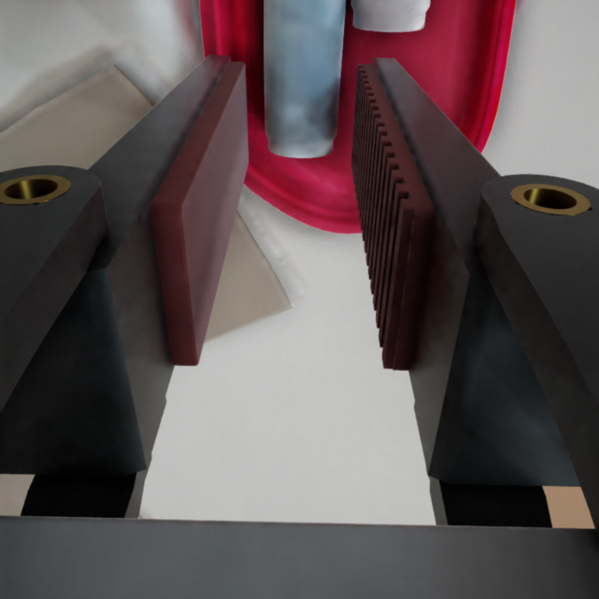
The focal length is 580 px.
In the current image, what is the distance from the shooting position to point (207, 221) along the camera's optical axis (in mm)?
74

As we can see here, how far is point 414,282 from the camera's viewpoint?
0.062 m

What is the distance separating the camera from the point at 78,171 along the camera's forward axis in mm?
50

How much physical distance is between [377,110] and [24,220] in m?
0.060

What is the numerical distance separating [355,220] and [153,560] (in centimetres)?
12.0

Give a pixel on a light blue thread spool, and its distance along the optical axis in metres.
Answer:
[303, 133], 0.118 metres

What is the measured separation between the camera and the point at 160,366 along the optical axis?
0.063 m

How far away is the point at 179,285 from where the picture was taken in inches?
2.46

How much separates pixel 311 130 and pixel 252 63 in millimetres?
22

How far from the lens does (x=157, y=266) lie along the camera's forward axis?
61 millimetres

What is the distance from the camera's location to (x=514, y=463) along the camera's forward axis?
0.181 feet

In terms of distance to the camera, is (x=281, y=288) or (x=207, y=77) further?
(x=281, y=288)

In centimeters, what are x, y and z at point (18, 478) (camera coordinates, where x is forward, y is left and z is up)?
(20.3, 9.9, -6.3)

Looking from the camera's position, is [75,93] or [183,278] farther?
[75,93]

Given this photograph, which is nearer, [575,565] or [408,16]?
[575,565]

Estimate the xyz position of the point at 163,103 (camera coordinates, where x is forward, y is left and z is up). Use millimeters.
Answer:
(85, 20, 29)

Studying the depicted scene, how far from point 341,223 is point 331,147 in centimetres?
2.0

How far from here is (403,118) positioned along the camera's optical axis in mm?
81
